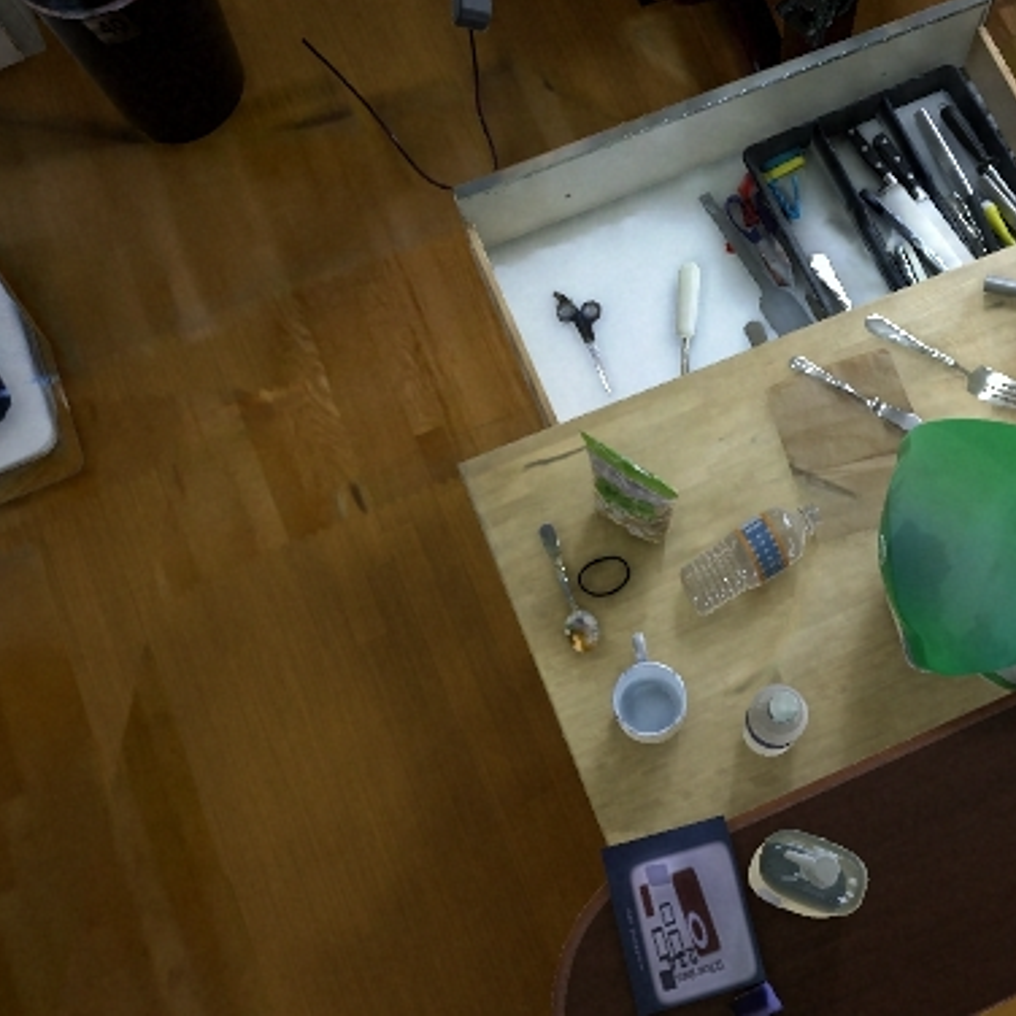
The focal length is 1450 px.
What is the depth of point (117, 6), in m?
2.429
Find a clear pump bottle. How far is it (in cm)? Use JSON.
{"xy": [787, 876], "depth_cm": 127.4}
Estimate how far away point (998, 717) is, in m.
1.512
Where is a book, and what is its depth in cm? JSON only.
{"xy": [701, 914], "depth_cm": 145.4}
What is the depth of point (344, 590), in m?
2.632
